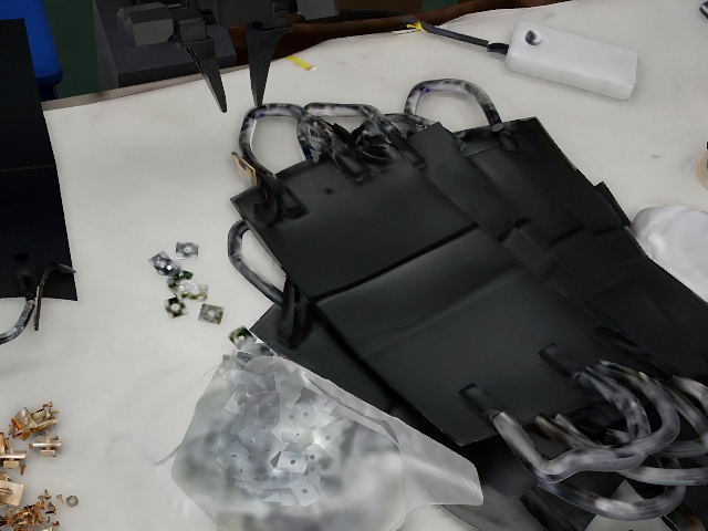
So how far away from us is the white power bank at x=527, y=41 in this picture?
1.41 metres.

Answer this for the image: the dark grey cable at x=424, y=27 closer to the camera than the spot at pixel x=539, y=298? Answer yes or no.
No.

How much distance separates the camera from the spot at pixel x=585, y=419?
1.07 metres.

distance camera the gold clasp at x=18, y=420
1.07 metres.

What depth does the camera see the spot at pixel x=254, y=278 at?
1.20 metres.

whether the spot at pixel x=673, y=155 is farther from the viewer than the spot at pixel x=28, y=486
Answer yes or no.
Yes.

